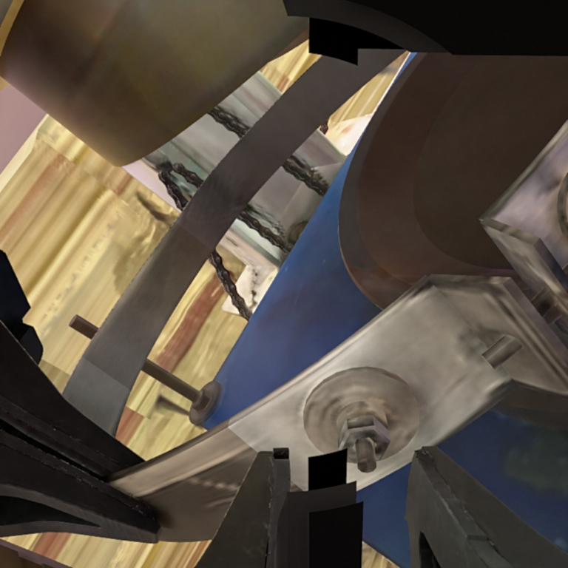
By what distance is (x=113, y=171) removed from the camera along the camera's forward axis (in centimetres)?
134.6

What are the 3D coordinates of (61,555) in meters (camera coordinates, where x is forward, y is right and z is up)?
(1.396, -0.499, -0.607)

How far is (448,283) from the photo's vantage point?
0.368 feet

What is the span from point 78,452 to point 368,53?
0.973 feet

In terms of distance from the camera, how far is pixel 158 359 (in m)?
1.49

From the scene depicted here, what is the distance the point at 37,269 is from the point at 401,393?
132.3 centimetres

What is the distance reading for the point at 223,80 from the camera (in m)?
0.12

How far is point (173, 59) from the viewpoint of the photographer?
0.411 feet

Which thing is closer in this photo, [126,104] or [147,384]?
[126,104]

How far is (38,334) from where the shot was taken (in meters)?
1.34

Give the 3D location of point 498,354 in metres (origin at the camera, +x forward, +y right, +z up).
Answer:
(0.111, 0.038, -0.013)

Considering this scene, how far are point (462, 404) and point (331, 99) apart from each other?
0.30 meters

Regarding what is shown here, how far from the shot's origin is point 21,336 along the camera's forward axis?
0.697ft

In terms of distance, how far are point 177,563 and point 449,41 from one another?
5.512 feet

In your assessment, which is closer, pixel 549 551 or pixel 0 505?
pixel 549 551

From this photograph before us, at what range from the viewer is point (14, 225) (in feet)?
4.27
